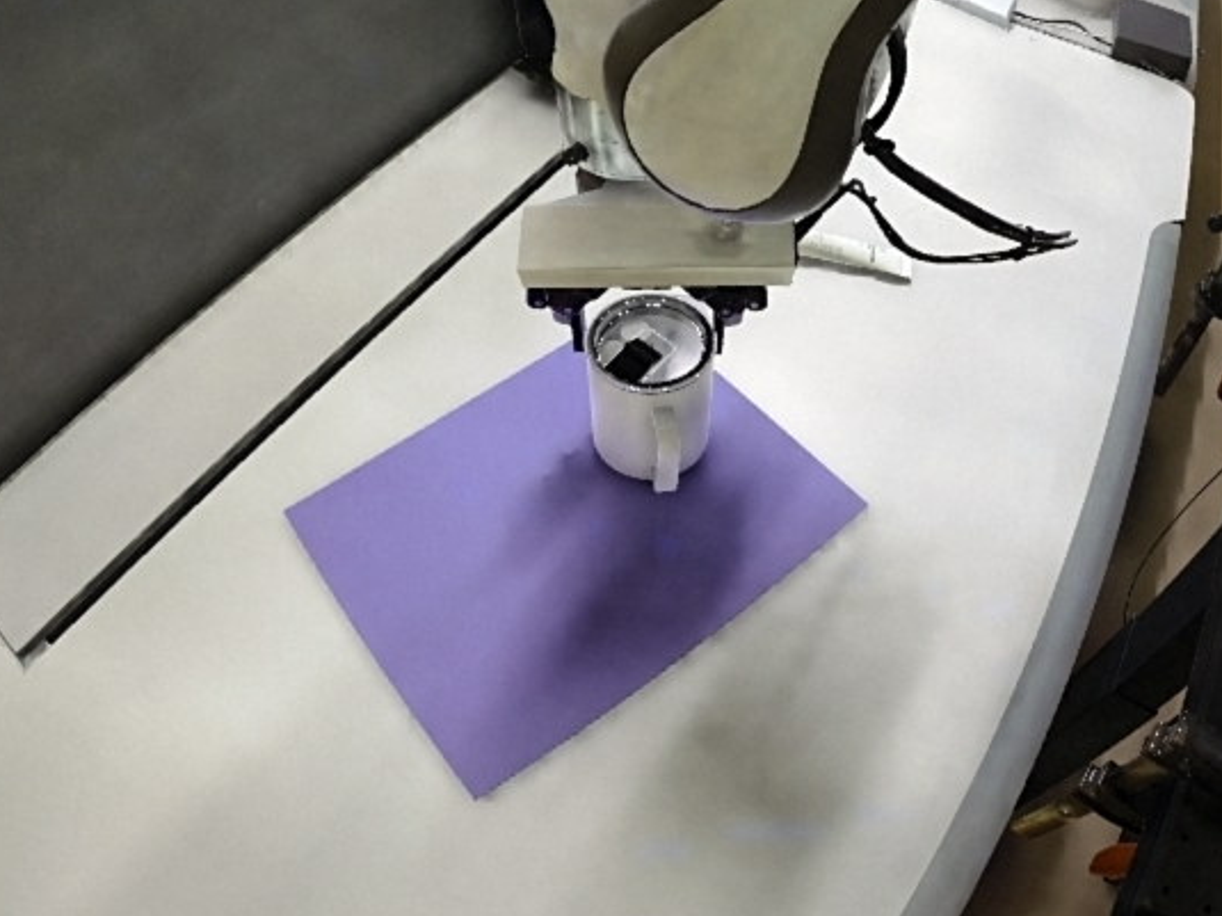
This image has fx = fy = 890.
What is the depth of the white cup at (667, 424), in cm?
60.6
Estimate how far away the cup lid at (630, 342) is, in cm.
57.3
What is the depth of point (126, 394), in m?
0.748
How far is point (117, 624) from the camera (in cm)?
58.9
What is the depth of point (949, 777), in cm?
43.1
